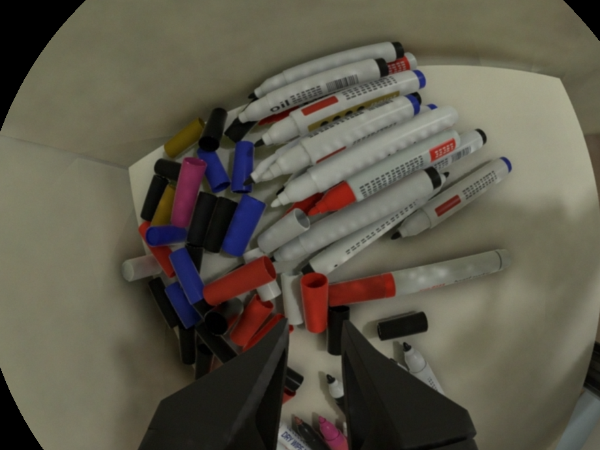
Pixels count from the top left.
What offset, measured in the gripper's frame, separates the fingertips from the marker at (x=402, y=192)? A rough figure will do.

5 cm to the right, 6 cm up, 5 cm forward

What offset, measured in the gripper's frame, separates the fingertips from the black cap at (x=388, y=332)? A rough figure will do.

5 cm to the right, 4 cm down, 4 cm forward

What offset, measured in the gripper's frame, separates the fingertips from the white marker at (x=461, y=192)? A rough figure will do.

11 cm to the right, 6 cm up, 7 cm forward

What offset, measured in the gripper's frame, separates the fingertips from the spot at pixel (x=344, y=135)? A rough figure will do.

2 cm to the right, 9 cm up, 6 cm forward

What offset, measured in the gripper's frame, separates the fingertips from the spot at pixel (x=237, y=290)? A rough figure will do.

5 cm to the left, 0 cm up, 3 cm forward

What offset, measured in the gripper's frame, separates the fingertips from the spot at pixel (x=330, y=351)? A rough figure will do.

1 cm to the right, 5 cm down, 3 cm forward

